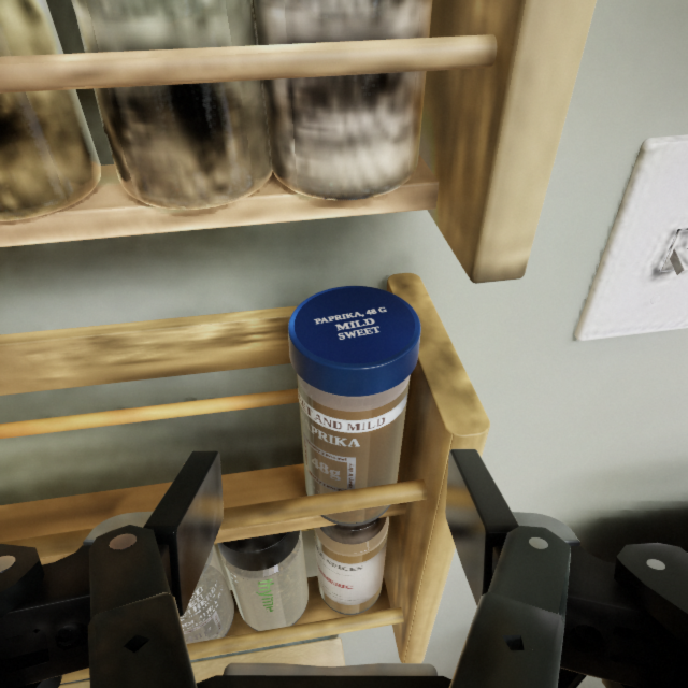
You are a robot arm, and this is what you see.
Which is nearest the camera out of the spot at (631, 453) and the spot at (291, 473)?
Looking at the spot at (631, 453) and the spot at (291, 473), what sits nearer the lens is the spot at (291, 473).
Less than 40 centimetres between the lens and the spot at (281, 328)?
Yes
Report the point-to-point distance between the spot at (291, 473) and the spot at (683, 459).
The spot at (291, 473) and the spot at (683, 459) sit about 32 centimetres from each other.
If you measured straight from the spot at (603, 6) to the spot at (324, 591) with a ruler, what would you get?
The estimated distance from the spot at (324, 591) to the spot at (603, 6) is 33 centimetres.
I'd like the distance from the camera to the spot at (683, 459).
The spot at (683, 459) appears at a camera distance of 40 centimetres.
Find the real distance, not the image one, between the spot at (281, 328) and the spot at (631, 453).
distance from the spot at (281, 328) to the spot at (631, 453) is roughly 29 centimetres
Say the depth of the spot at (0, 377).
The spot at (0, 377) lies at roughly 24 centimetres from the camera.
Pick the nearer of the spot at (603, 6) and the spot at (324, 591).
Of the spot at (324, 591) and the spot at (603, 6), the one nearer the lens is the spot at (603, 6).
